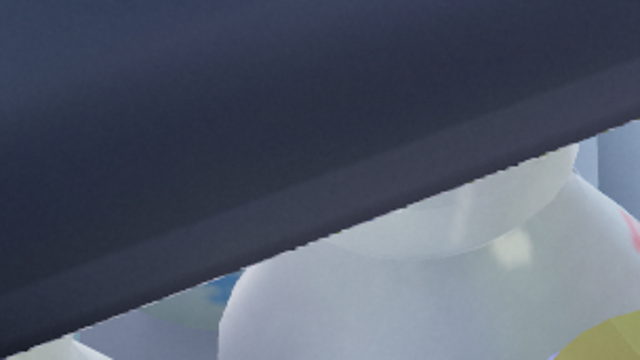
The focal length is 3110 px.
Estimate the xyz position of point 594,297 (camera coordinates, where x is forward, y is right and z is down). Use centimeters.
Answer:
(33.7, 3.0, 1.3)

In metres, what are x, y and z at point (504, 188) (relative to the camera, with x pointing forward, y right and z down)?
(0.322, 0.019, 0.001)

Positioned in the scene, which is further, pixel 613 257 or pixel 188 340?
pixel 188 340

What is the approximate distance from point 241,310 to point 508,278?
3.6 centimetres

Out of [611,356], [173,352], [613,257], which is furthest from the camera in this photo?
[173,352]

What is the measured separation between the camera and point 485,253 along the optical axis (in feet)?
1.079

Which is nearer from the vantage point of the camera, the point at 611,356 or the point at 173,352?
the point at 611,356

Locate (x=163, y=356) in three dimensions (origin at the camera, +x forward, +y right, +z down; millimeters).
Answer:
(387, -19, 22)

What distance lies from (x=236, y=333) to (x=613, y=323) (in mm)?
67

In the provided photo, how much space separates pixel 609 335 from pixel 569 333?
41mm

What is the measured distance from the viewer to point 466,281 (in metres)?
0.329

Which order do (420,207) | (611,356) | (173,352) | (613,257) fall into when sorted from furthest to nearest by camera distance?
(173,352), (613,257), (420,207), (611,356)

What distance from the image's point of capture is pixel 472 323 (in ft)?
1.086

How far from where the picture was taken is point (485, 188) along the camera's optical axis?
1.055ft

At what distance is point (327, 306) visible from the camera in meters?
0.336

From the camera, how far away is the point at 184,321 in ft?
1.282

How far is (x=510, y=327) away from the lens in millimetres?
332

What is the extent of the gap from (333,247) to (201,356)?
5.8cm

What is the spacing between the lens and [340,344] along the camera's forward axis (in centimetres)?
33.5

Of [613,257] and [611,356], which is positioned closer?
[611,356]

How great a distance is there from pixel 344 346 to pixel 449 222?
2.2cm

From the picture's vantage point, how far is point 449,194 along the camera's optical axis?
0.321 metres
